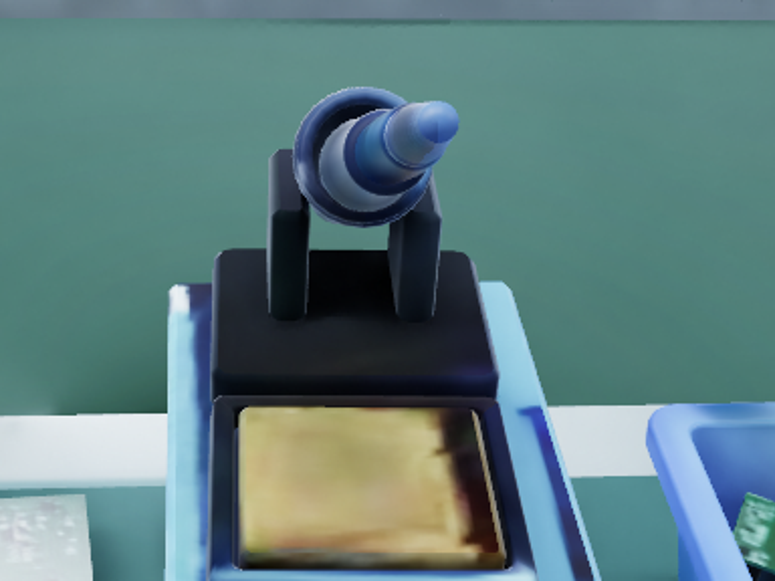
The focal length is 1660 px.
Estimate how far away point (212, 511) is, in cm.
41.4
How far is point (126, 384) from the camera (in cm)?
65.1
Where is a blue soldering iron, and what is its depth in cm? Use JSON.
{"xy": [370, 144], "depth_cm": 34.4}
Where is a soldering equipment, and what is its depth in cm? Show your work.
Location: (329, 513)
Endpoints: (238, 489), (491, 489)
Apparent span = 491 - 238 = 253 px
Real span: about 6.4 cm
Distance = focal length * real span / apparent span = 1660 * 6.4 / 253 = 42.0 cm
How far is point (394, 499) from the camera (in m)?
0.417
